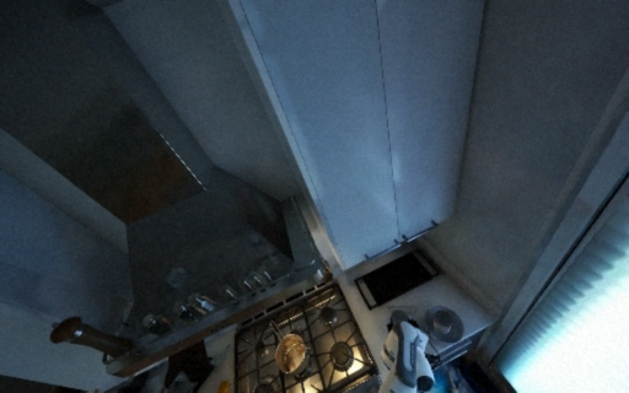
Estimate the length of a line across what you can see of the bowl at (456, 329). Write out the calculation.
True span ~ 17.6 cm
Opposite edges: (432, 337), (455, 313)
Span in pixels = sqrt((455 - 432)**2 + (337 - 313)**2) = 33 px
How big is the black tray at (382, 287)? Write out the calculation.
True span ~ 51.6 cm
Opposite edges: (361, 295), (429, 261)
Span in pixels = sqrt((429 - 361)**2 + (295 - 261)**2) = 76 px
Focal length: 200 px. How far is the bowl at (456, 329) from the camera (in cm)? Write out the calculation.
Depth = focal length * true span / span in pixels = 200 * 17.6 / 33 = 106.7 cm
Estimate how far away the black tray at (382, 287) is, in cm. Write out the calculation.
Depth = focal length * true span / span in pixels = 200 * 51.6 / 76 = 135.8 cm
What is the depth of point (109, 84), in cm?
47.4
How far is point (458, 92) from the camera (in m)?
0.659
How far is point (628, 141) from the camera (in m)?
0.437
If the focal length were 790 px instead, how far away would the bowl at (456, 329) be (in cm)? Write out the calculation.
Depth = focal length * true span / span in pixels = 790 * 17.6 / 33 = 421.3 cm
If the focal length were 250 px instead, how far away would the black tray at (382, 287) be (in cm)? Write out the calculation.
Depth = focal length * true span / span in pixels = 250 * 51.6 / 76 = 169.7 cm
